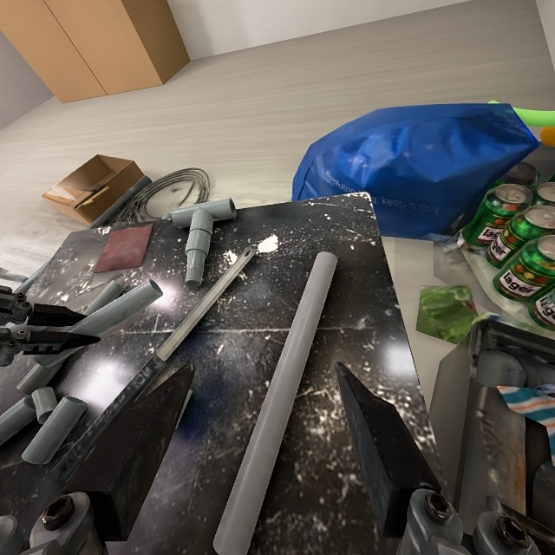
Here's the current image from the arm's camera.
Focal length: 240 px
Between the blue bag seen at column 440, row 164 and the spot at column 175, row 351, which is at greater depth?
the blue bag seen at column 440, row 164
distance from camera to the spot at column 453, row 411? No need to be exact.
12 in
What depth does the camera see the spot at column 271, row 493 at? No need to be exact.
8 in
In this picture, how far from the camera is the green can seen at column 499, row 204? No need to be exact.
16 in
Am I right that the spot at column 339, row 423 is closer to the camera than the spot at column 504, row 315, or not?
yep
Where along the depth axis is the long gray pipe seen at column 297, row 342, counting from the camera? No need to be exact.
10 in
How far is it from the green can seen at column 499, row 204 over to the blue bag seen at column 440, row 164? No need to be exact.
5 in
